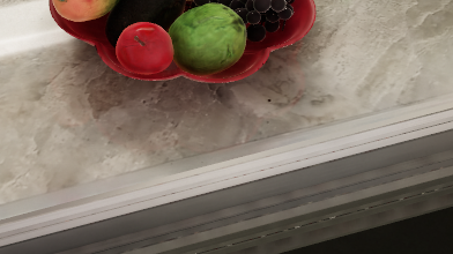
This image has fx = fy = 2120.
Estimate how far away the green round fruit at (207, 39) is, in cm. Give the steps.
True size ≈ 6.3 cm
Edge pixels: (197, 7), (218, 72)
Apparent size = √((218 − 197)² + (72 − 7)²) = 68 px
Depth = focal length × true size ÷ apparent size = 2120 × 6.3 ÷ 68 = 196.4 cm
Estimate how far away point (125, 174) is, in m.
1.873
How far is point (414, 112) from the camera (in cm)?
194.3
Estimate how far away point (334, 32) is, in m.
2.004
